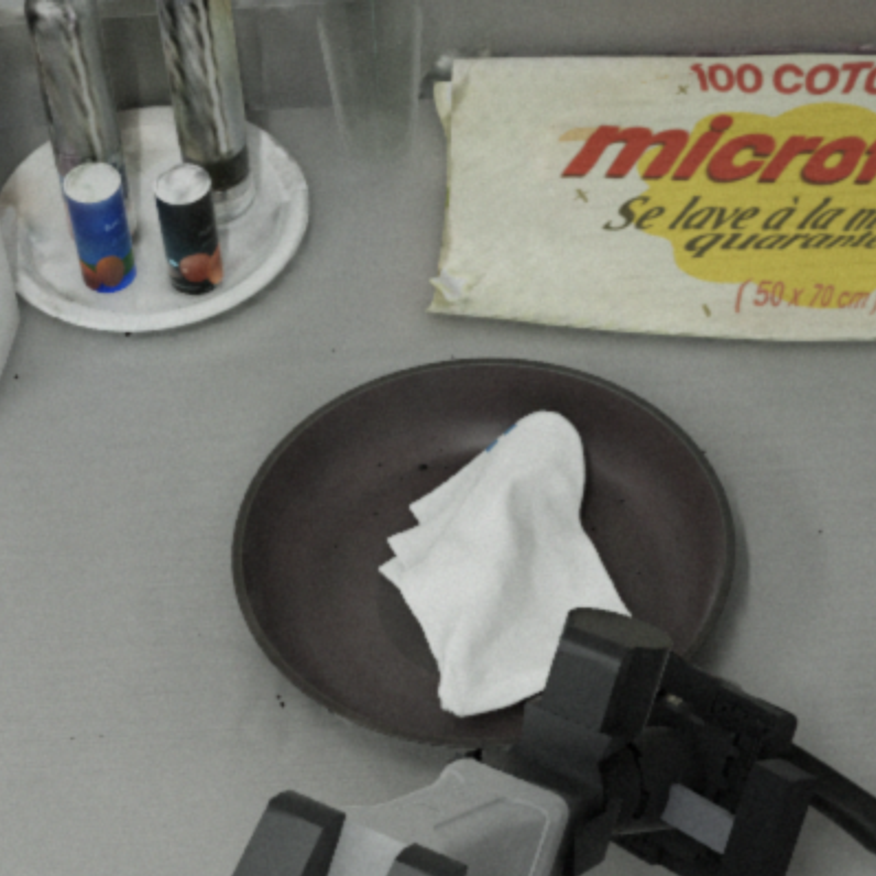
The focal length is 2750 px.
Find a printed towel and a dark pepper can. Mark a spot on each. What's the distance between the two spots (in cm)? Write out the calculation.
Printed towel: pixel (668, 192), depth ≈ 196.4 cm
Dark pepper can: pixel (179, 234), depth ≈ 190.2 cm
Offset in the image plane ≈ 34.8 cm
Depth offset = 196.4 − 190.2 = 6.2 cm
Total distance = √(offset in the image plane² + depth offset²) = √(34.8² + 6.2²) = 35.3 cm
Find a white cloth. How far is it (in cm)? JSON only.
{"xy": [516, 597], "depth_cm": 170.9}
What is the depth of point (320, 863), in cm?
120.7
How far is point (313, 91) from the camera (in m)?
2.05
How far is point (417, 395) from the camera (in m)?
1.82
